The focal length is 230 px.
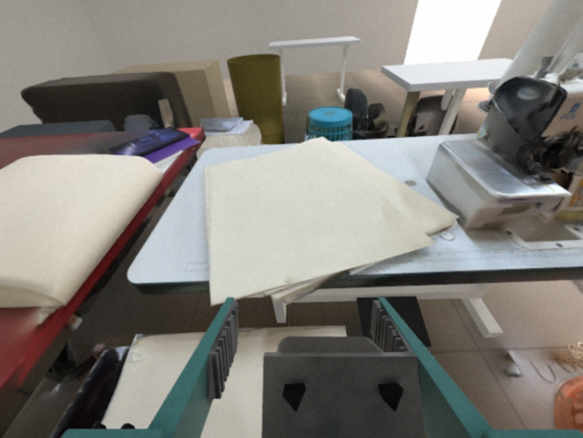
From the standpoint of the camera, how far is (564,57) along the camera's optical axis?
0.57m

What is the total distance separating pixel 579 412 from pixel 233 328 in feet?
4.05

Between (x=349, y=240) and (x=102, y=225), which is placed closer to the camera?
(x=349, y=240)

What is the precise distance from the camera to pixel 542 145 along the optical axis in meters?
0.39

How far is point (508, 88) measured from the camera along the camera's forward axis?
416 millimetres

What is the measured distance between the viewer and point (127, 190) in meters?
0.53

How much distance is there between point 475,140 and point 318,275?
0.49 metres

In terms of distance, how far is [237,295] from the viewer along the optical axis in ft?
1.14

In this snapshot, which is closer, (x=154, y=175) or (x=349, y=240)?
(x=349, y=240)

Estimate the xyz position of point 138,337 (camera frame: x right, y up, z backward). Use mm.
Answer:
(-302, -232, -451)

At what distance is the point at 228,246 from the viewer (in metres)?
0.42

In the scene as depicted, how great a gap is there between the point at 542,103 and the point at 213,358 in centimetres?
55.9

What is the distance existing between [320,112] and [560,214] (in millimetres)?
1361

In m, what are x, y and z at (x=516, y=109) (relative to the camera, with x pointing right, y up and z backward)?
(0.397, 0.192, -0.403)

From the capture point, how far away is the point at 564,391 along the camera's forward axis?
803 mm

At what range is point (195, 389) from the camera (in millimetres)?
82

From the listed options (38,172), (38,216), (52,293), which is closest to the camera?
(52,293)
